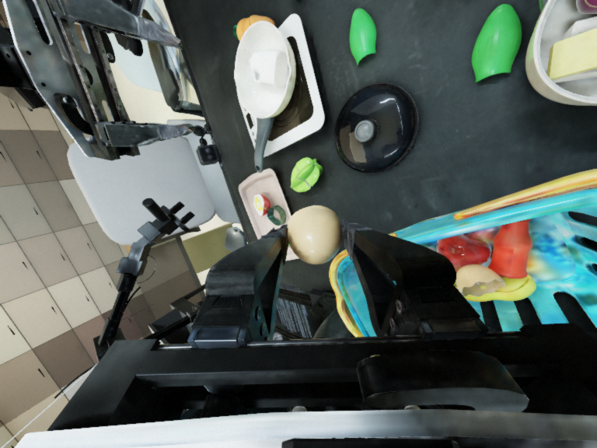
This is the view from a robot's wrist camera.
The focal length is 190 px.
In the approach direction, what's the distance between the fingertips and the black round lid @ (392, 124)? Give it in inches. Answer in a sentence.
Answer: The approach-axis offset between the TCP and the black round lid @ (392, 124) is 6 in.
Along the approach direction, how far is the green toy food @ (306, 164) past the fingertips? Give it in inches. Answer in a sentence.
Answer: Depth-wise, along the approach, the green toy food @ (306, 164) lies in front of the fingers by 8 in.
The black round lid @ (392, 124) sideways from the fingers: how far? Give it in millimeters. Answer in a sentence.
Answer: I need to move sideways to line up with the black round lid @ (392, 124), and the move is 111 mm right.
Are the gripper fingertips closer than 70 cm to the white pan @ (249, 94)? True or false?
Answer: True
